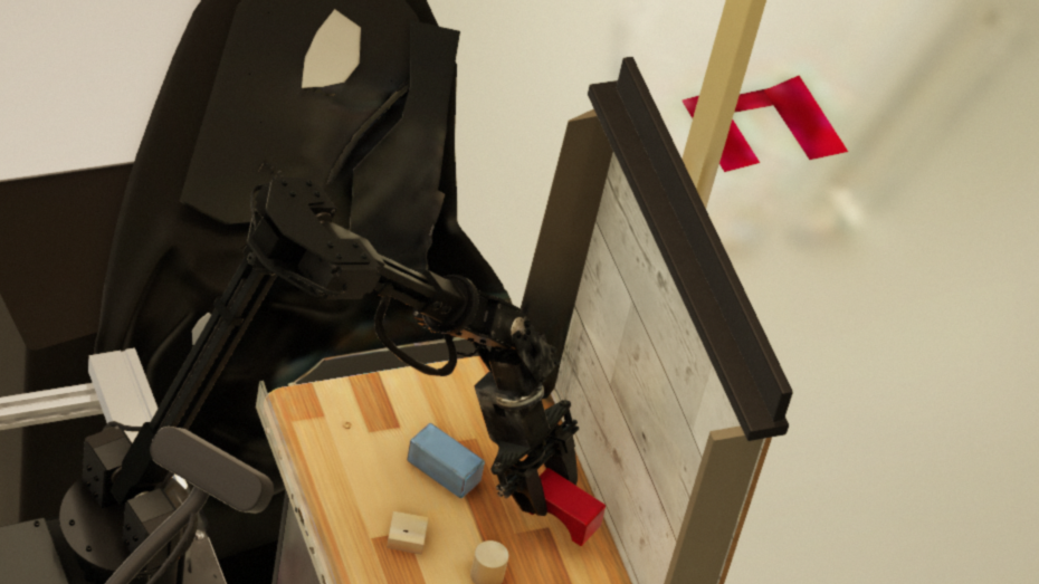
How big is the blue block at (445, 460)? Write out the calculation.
Real size ≈ 6.7 cm
Opposite edges: (413, 437), (478, 483)
Size in pixels = √((478 − 413)² + (483 − 437)²) = 80 px
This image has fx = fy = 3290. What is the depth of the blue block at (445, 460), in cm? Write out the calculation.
Distance from the camera = focal length × real size ÷ size in pixels = 3290 × 6.7 ÷ 80 = 275.5 cm
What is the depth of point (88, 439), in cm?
252.0
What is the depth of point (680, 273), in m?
2.434
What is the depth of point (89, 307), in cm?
288.9
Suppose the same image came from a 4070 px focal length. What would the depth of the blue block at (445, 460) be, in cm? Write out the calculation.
Distance from the camera = focal length × real size ÷ size in pixels = 4070 × 6.7 ÷ 80 = 340.9 cm
